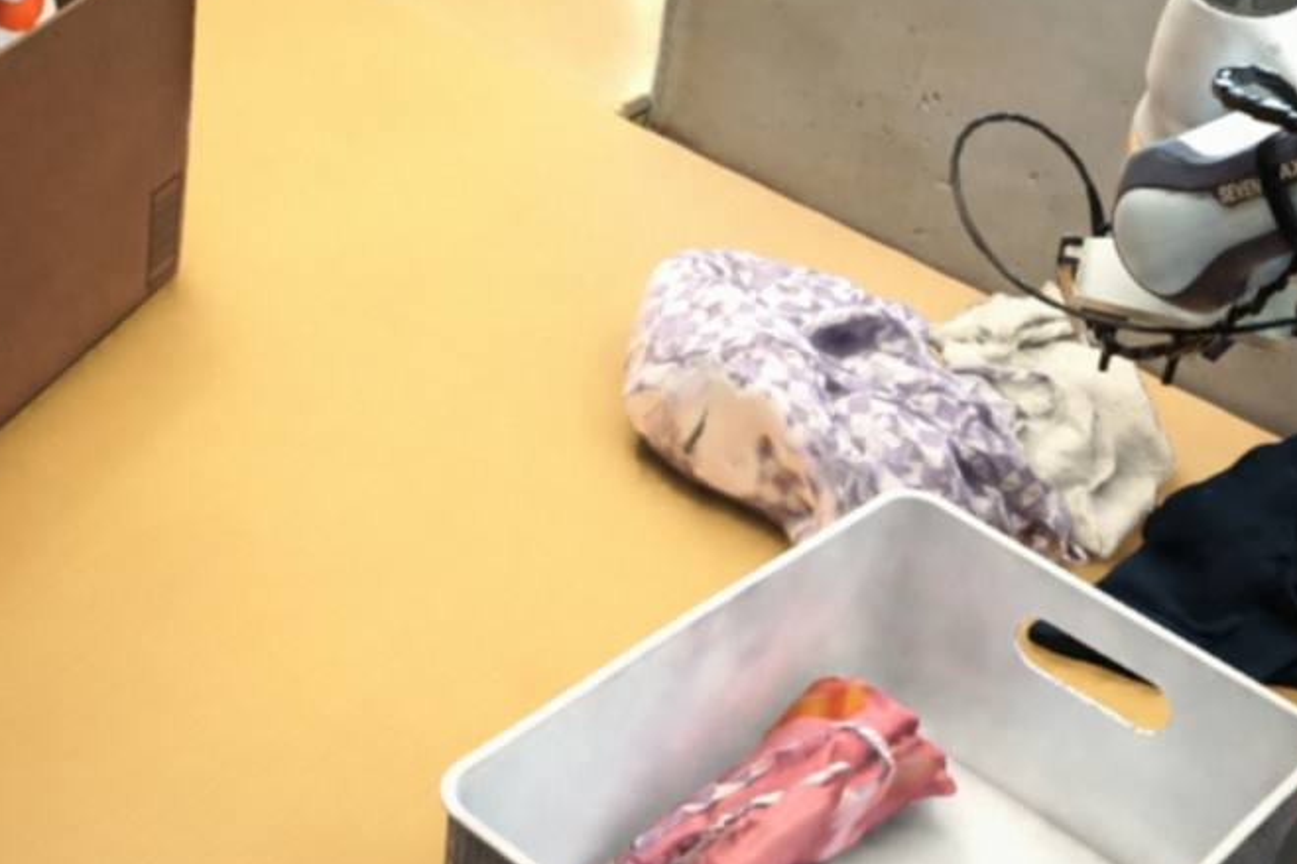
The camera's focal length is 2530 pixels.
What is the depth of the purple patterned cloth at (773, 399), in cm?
165.7
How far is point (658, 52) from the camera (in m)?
2.050
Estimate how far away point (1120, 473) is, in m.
1.737
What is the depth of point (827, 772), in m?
1.313
